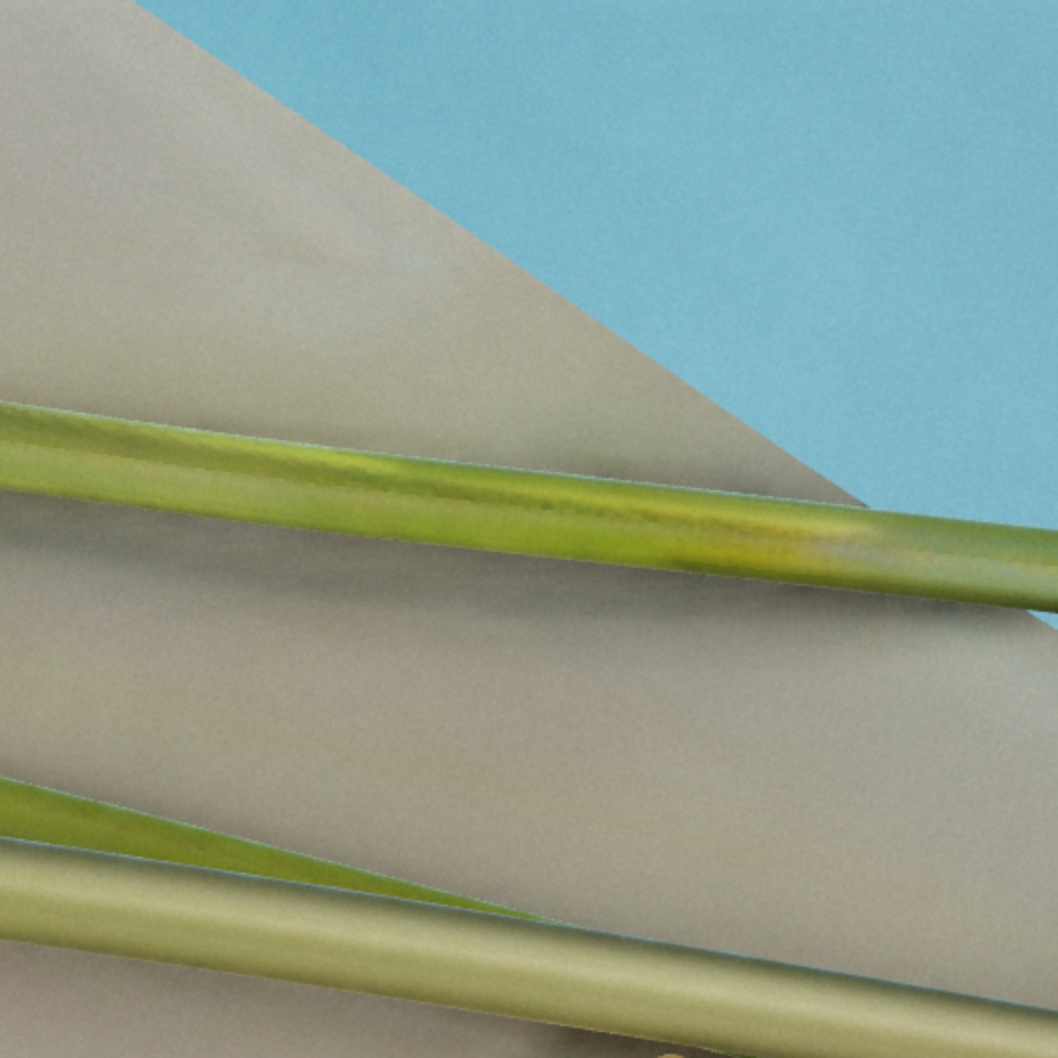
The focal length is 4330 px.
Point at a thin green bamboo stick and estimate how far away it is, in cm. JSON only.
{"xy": [925, 1031], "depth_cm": 56.2}
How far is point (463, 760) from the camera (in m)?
0.627
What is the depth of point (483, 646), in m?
0.640
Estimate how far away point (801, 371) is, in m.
1.372
